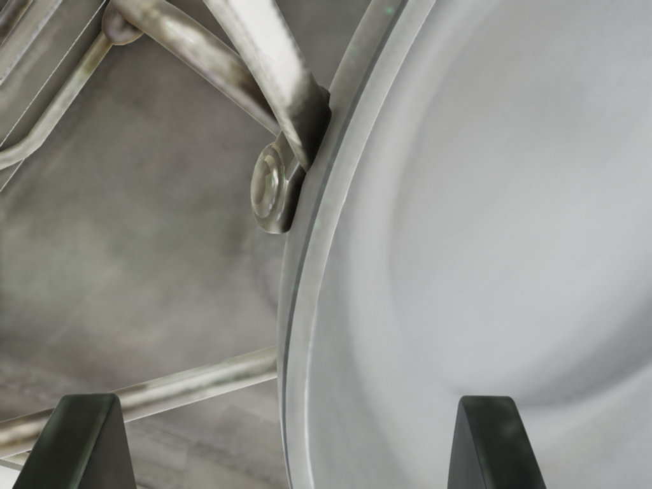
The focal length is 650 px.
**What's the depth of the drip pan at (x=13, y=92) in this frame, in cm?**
13.2 cm.

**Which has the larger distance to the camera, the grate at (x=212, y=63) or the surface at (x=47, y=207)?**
The surface at (x=47, y=207), it's more distant.

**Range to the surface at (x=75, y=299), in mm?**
It's 180 mm away.

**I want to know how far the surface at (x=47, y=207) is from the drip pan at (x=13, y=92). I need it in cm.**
Close to 4.1 cm.

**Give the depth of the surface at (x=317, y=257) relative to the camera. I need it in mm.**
I'd estimate 81 mm.

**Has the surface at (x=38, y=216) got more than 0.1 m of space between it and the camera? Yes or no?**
Yes.

